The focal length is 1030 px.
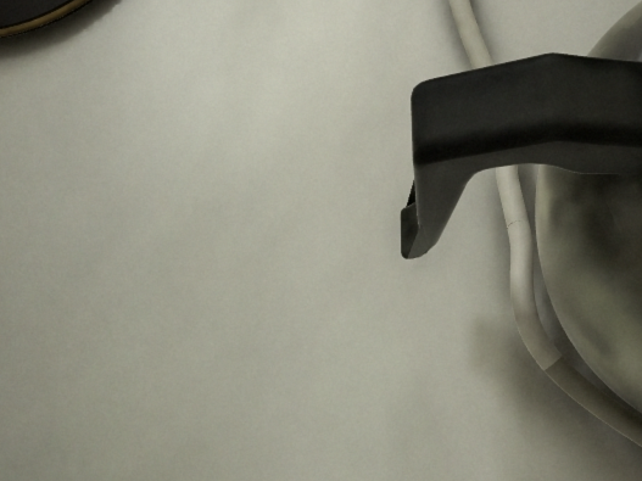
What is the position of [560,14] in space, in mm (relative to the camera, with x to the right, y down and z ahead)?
(105, -99, 448)

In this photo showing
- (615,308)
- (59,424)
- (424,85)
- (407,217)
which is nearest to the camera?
(424,85)

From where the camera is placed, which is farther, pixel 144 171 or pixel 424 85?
pixel 144 171

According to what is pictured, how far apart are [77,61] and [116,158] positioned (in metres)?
0.058

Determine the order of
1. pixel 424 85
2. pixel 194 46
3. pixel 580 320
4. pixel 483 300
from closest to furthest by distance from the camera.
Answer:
pixel 424 85, pixel 580 320, pixel 483 300, pixel 194 46

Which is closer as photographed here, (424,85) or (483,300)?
(424,85)

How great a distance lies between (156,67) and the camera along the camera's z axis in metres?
0.492

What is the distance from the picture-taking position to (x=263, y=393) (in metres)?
0.434

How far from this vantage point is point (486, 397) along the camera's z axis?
0.411 m

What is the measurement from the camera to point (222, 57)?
485mm

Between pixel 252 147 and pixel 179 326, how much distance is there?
0.086m

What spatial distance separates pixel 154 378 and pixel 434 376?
0.121 metres

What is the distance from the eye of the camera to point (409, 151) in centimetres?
44.8

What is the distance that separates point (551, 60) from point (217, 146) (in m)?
0.232

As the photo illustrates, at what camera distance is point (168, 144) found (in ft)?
1.571

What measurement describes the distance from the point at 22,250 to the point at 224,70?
0.409ft

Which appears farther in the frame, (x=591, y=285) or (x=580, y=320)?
(x=580, y=320)

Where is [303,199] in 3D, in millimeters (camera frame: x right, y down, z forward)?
(-7, -18, 454)

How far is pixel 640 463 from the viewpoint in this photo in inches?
15.33

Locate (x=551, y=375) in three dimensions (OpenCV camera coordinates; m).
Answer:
(0.083, 0.049, 0.370)

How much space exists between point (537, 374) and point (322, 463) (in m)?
0.094

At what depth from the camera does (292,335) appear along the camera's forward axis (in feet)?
1.438

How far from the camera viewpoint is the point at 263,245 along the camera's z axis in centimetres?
45.3
